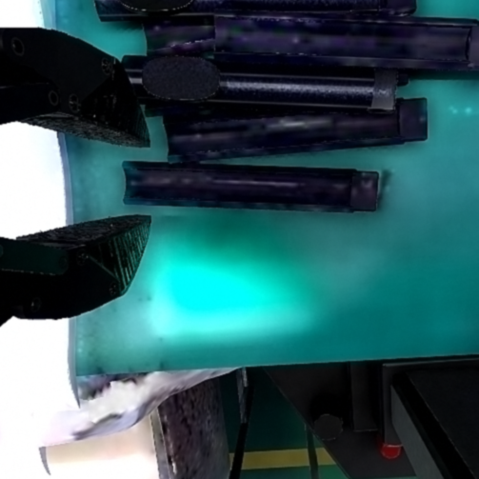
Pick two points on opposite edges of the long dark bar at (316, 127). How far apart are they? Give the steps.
Actual size: about 13.0 cm
Opposite edges: (167, 140), (427, 118)
Apparent size = sqrt((427 - 167)^2 + (140 - 118)^2) = 261 px
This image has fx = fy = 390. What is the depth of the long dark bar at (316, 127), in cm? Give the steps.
Distance = focal length * actual size / apparent size = 390 * 13.0 / 261 = 19.4 cm
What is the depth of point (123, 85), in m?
0.151
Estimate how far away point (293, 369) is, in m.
0.715
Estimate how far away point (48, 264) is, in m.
0.116
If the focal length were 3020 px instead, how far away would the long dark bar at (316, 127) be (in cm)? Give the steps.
Distance = focal length * actual size / apparent size = 3020 * 13.0 / 261 = 150.4 cm
